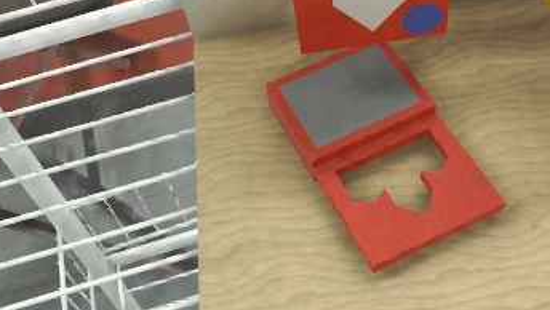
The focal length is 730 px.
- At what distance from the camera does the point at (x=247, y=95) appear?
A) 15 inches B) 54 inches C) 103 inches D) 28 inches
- A
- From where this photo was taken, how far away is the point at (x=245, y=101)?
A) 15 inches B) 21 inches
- A
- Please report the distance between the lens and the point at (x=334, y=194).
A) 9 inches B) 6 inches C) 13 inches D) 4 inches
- C
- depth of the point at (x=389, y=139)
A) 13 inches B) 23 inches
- A
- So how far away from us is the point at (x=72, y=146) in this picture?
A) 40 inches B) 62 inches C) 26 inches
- B
